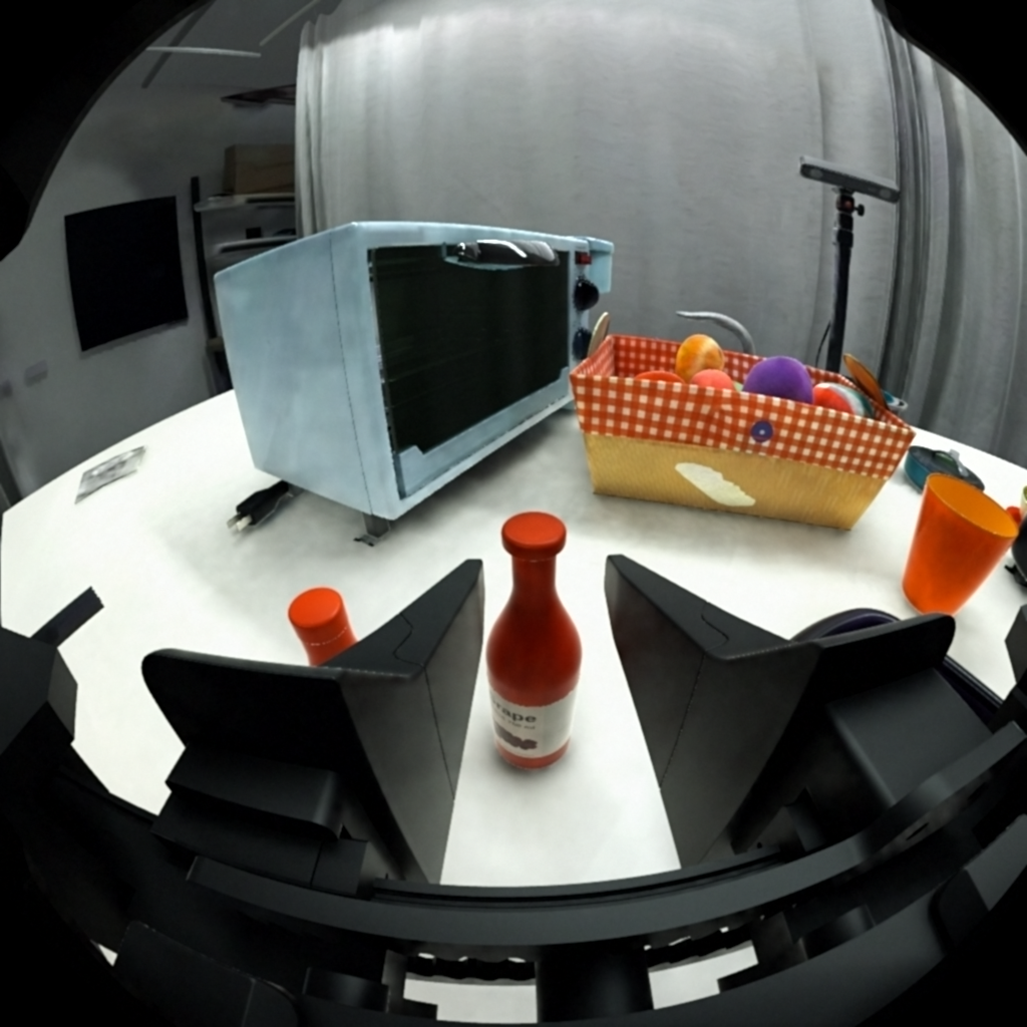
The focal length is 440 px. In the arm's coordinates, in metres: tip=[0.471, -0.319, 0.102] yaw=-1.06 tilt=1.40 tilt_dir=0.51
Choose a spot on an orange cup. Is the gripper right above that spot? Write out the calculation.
Orange cup: pixel (961, 540)
Where the gripper would land: (543, 615)
Offset right in the image ≈ 0.252 m
Offset up in the image ≈ 0.040 m
Image right, in the arm's axes = (cos(yaw), sin(yaw)) = (cos(-1.06), sin(-1.06)) = (0.489, -0.872)
Image up, in the arm's axes = (-sin(yaw), cos(yaw)) = (0.872, 0.489)
Move = offset right * image right + offset up * image up = 0.252 * (0.489, -0.872) + 0.040 * (0.872, 0.489) = (0.158, -0.200) m
Goal = tip + move = (0.471, -0.319) + (0.158, -0.200) = (0.629, -0.519) m
Length of the move = sqrt(0.158^2 + (-0.200)^2) = 0.255 m
Lined up (within 0.02 m)? 0.255 >= 0.02, so no
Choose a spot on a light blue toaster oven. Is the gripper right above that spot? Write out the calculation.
Light blue toaster oven: pixel (494, 323)
Where the gripper would land: (543, 615)
Offset right in the image ≈ -0.019 m
Offset up in the image ≈ 0.244 m
Image right, in the arm's axes = (cos(yaw), sin(yaw)) = (cos(-1.06), sin(-1.06)) = (0.489, -0.872)
Image up, in the arm's axes = (-sin(yaw), cos(yaw)) = (0.872, 0.489)
Move = offset right * image right + offset up * image up = -0.019 * (0.489, -0.872) + 0.244 * (0.872, 0.489) = (0.203, 0.136) m
Goal = tip + move = (0.471, -0.319) + (0.203, 0.136) = (0.674, -0.183) m
Length of the move = sqrt(0.203^2 + 0.136^2) = 0.244 m
Lined up (within 0.02 m)? 0.244 >= 0.02, so no
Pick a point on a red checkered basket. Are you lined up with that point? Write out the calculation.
Red checkered basket: pixel (629, 451)
Where the gripper would land: (543, 615)
Offset right in the image ≈ 0.075 m
Offset up in the image ≈ 0.195 m
Image right, in the arm's axes = (cos(yaw), sin(yaw)) = (cos(-1.06), sin(-1.06)) = (0.489, -0.872)
Image up, in the arm's axes = (-sin(yaw), cos(yaw)) = (0.872, 0.489)
Move = offset right * image right + offset up * image up = 0.075 * (0.489, -0.872) + 0.195 * (0.872, 0.489) = (0.207, 0.030) m
Goal = tip + move = (0.471, -0.319) + (0.207, 0.030) = (0.678, -0.289) m
Length of the move = sqrt(0.207^2 + 0.030^2) = 0.209 m
Lined up (within 0.02 m)? 0.209 >= 0.02, so no
